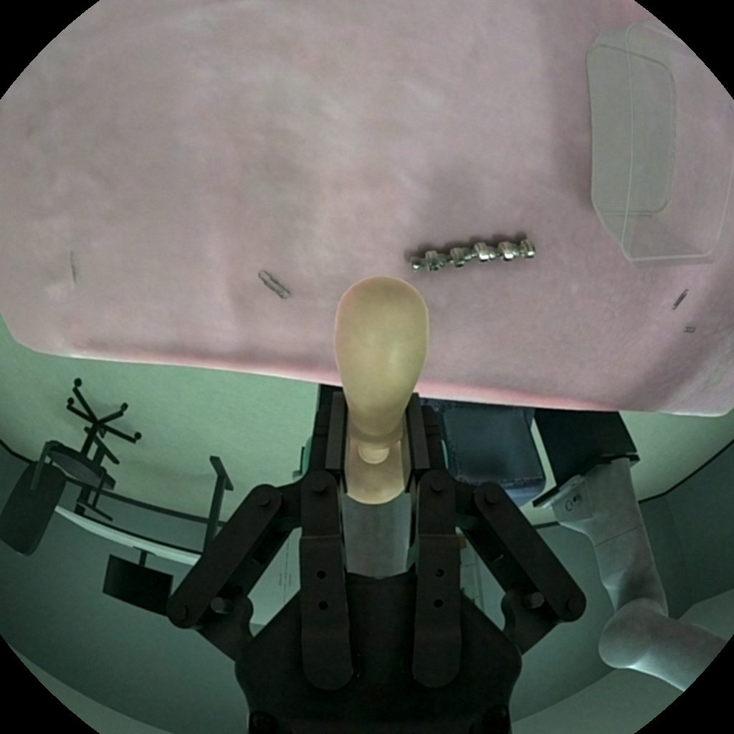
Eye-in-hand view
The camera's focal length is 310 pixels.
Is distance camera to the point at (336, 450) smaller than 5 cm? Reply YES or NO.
NO
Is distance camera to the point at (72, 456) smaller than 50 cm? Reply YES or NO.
NO
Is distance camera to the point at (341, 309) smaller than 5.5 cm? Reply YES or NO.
NO
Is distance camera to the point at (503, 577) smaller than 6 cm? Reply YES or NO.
NO
